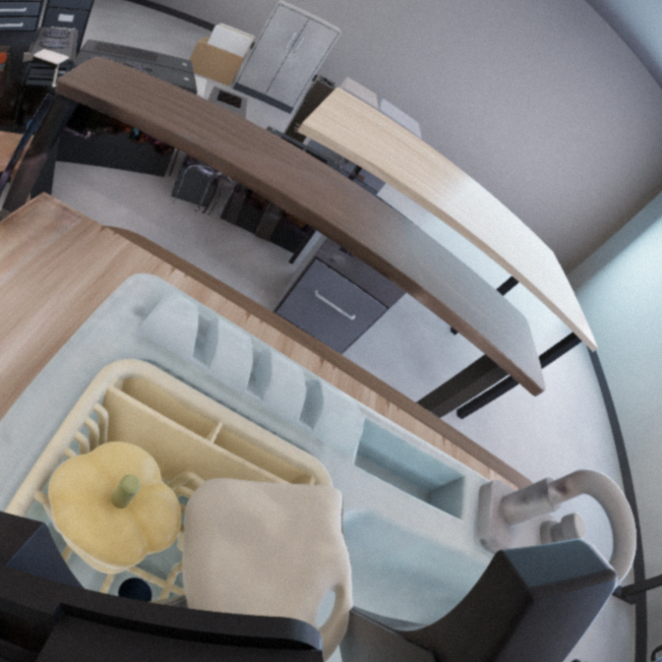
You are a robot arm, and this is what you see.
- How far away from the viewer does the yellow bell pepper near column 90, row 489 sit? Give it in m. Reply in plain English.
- The distance from the camera to the yellow bell pepper near column 90, row 489 is 0.112 metres.
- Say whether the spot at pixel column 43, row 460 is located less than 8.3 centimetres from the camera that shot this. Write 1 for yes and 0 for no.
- 0
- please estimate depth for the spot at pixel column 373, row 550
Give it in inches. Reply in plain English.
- From the lens, the spot at pixel column 373, row 550 is about 9.0 inches away.
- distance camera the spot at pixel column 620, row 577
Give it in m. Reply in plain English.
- Looking through the camera, the spot at pixel column 620, row 577 is about 0.170 metres away.
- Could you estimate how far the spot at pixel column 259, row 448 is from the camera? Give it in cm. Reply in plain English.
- From where the picture was taken, the spot at pixel column 259, row 448 is about 18.8 centimetres away.
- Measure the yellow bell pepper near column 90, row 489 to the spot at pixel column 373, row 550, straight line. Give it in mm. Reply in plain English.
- The distance of the yellow bell pepper near column 90, row 489 from the spot at pixel column 373, row 550 is about 184 millimetres.
